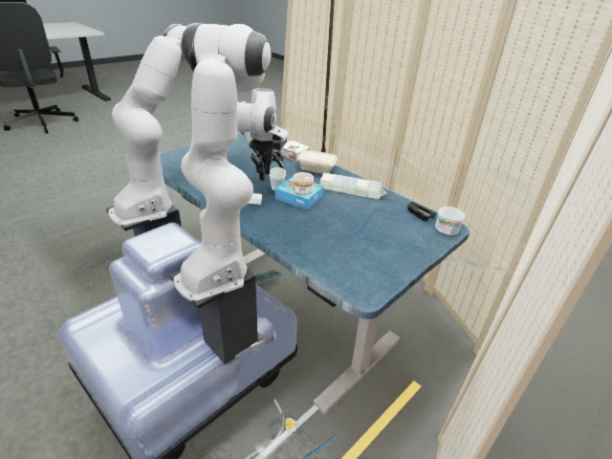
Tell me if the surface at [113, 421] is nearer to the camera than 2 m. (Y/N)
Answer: Y
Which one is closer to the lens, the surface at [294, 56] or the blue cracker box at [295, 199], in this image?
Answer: the blue cracker box at [295, 199]
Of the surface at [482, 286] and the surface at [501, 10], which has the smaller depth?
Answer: the surface at [501, 10]
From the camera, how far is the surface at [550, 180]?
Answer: 1.46 m
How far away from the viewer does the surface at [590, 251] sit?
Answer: 0.61 m
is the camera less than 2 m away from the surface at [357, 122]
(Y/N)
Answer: N
